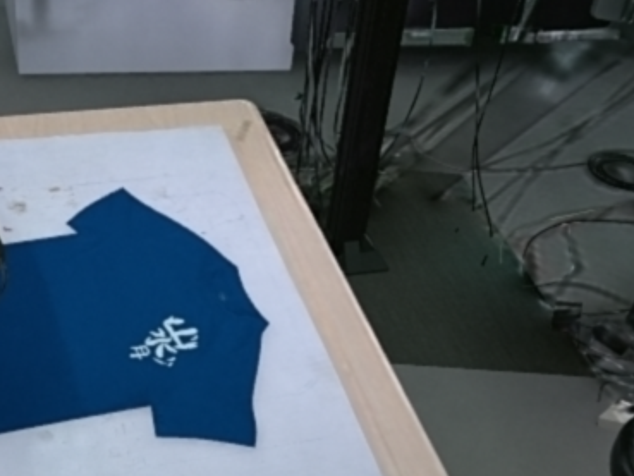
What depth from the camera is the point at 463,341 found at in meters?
2.376

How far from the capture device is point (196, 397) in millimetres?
1204

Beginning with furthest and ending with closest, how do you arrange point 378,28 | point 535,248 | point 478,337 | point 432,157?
point 432,157
point 535,248
point 478,337
point 378,28

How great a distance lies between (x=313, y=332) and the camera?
132.8 cm

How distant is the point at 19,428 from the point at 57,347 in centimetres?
13.2

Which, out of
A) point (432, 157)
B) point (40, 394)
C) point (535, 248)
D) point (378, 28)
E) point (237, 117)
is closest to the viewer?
point (40, 394)

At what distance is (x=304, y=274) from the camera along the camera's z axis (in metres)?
1.450

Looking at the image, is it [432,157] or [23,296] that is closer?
[23,296]

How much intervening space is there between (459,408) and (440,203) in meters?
0.731

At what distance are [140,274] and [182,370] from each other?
18.5cm

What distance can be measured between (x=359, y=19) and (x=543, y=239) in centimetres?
82.6

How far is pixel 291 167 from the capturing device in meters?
2.849

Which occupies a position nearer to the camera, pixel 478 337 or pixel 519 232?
pixel 478 337

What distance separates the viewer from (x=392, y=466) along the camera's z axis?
119.5 centimetres

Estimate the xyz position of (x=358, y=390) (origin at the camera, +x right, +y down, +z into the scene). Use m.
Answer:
(0.049, 0.185, 1.283)

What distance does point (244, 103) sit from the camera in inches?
70.66

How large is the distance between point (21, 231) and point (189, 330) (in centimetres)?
30.3

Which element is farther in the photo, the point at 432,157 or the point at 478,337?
the point at 432,157

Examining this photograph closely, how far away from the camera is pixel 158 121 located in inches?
67.71

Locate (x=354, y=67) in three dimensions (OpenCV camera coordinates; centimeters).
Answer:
(7.8, -36.2, 228.9)

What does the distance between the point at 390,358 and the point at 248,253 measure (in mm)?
929

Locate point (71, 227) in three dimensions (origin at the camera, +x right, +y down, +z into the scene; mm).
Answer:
(-338, -15, 1432)

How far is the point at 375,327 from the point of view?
237.5cm
